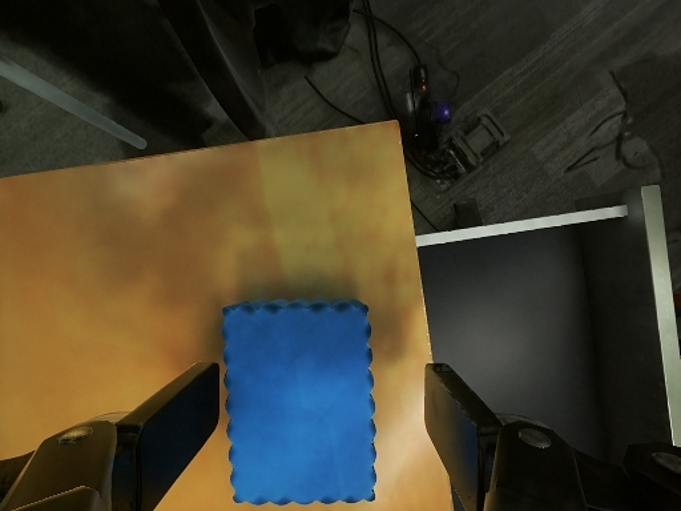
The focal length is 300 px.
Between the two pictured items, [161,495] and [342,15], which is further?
[342,15]

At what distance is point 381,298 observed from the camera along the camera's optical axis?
0.390ft

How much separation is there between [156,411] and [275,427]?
3.8cm

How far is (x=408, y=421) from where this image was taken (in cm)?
12.0

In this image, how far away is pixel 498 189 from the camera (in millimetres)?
1002

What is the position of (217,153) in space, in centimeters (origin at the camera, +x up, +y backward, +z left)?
(4.0, -11.7, 4.8)

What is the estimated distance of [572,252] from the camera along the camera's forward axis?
33.1cm

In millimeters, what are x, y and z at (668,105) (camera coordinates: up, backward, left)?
(500, -1004, -1095)

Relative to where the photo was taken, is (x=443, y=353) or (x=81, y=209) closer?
(x=81, y=209)

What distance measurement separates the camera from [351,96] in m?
0.988

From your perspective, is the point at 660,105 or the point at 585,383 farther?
the point at 660,105

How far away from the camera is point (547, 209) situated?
100.6 centimetres

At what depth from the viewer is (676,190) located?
1.011 meters

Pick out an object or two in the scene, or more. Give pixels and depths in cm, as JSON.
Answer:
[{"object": "blue foam sponge", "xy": [269, 358], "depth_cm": 9.3}]

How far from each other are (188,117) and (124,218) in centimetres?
105.3

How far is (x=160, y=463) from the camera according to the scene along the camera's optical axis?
0.068m

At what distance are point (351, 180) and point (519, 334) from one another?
312 millimetres

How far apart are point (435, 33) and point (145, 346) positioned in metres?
1.220
